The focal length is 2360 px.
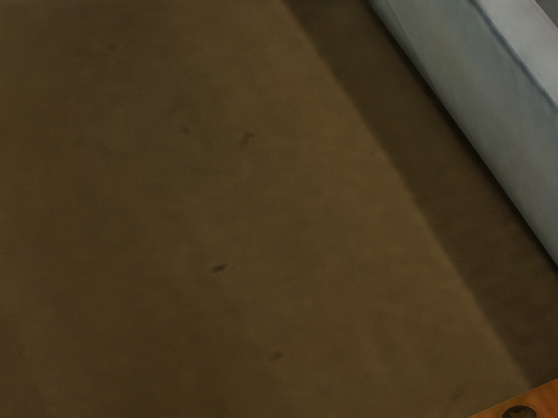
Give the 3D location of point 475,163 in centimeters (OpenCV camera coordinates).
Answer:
(5.0, -1.2, 60.4)

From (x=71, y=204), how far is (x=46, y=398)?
6.7 centimetres

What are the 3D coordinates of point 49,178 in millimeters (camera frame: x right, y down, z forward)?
(-64, -9, 658)

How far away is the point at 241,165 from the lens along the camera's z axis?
0.63 m

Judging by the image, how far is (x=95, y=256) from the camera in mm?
629

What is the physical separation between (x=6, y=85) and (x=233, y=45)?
72 mm

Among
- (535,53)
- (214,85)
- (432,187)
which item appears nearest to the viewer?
(535,53)

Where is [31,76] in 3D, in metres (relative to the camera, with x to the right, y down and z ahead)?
(-0.073, -0.039, 0.691)

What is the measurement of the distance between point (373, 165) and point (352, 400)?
0.07 metres

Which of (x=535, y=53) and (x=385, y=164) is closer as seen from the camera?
(x=535, y=53)

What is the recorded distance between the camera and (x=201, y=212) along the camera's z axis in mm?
626

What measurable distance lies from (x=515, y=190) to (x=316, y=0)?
0.11m

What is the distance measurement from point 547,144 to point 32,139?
0.19 meters

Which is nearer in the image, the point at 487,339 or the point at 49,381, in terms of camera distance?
the point at 487,339

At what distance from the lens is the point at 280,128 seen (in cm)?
63.8

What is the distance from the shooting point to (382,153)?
0.62 metres

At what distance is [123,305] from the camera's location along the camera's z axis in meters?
0.61

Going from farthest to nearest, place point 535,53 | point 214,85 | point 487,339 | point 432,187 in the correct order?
point 214,85 → point 432,187 → point 487,339 → point 535,53

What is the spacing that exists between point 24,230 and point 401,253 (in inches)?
4.51

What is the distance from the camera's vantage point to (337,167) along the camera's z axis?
62.0cm

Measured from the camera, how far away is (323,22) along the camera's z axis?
26.07 inches

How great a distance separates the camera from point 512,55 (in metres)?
0.53

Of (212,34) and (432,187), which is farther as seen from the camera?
(212,34)
